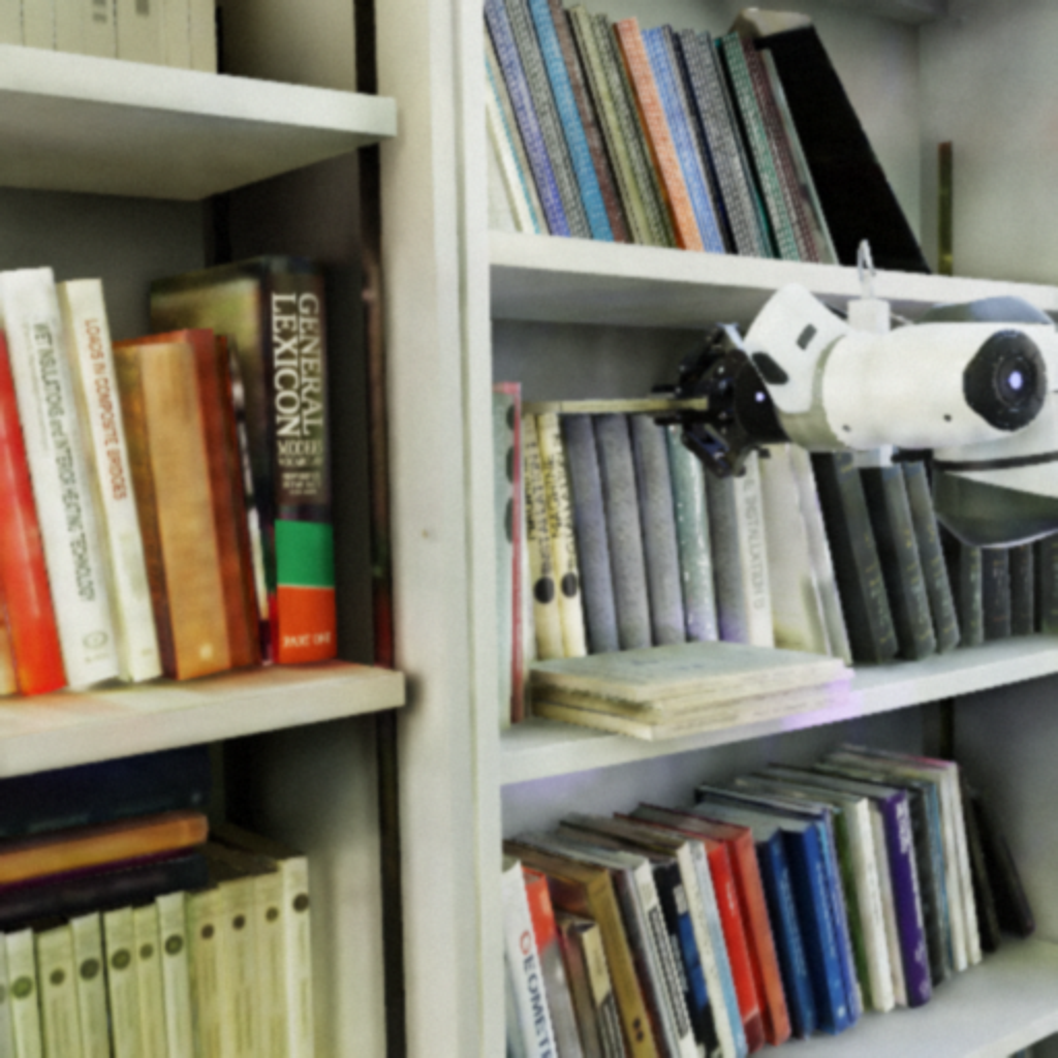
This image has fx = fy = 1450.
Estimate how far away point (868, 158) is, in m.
1.440
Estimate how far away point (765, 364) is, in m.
1.057
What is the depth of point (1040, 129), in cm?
172.3
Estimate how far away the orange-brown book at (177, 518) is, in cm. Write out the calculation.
True span ~ 23.3 cm
Endpoints: (152, 345), (200, 675)
Span in the image = sqrt((200 - 152)**2 + (675 - 345)**2) = 333 px
Depth = focal length * true span / span in the image = 1450 * 23.3 / 333 = 101.5 cm
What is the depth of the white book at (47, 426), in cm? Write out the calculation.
True span ~ 28.3 cm
Endpoints: (21, 271), (91, 681)
Span in the image = sqrt((91 - 21)**2 + (681 - 271)**2) = 416 px
Depth = focal length * true span / span in the image = 1450 * 28.3 / 416 = 98.6 cm
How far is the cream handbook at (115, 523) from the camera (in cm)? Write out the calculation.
True span ~ 27.7 cm
Endpoints: (80, 281), (138, 679)
Span in the image = sqrt((138 - 80)**2 + (679 - 281)**2) = 402 px
Depth = focal length * true span / span in the image = 1450 * 27.7 / 402 = 99.9 cm
